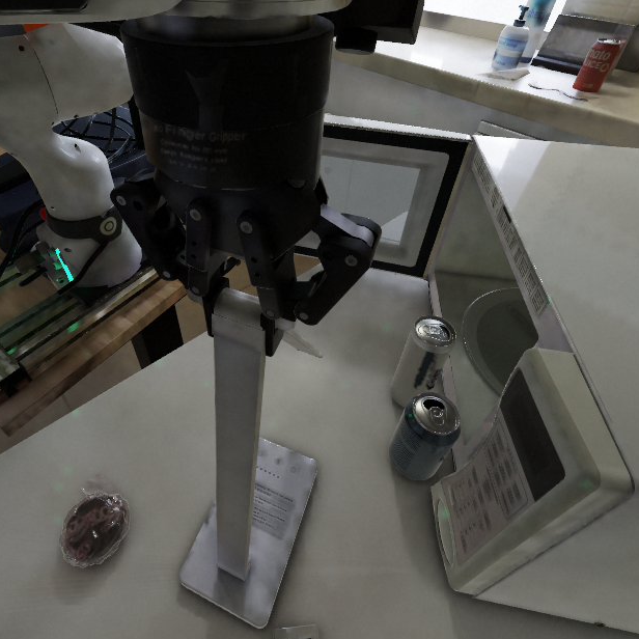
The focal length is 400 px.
Q1. Estimate how far from the lens the tall silver can at <409, 376> is. (Unit: cm)
A1. Approx. 56 cm.

Q2. How broad is the wrapped snack at <85, 543> in cm?
A2. Approx. 7 cm.

Q3. How far does the soap bottle at <515, 34> sit from the short blue can at <422, 434> in cm?
A3. Approx. 126 cm.

Q4. Identify the one closer to the camera: the white desk lamp at <250, 509> or the short blue can at <422, 434>.
A4. The white desk lamp.

